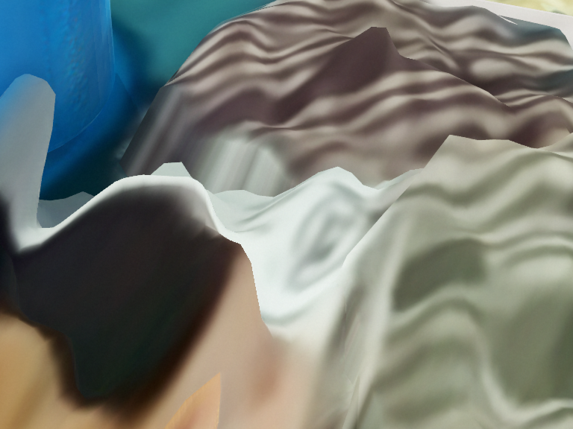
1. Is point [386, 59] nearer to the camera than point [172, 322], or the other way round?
Point [172, 322]
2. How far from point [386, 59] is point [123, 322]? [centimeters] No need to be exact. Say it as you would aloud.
Fifteen centimetres
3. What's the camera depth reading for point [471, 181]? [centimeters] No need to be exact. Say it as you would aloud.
Forty-six centimetres
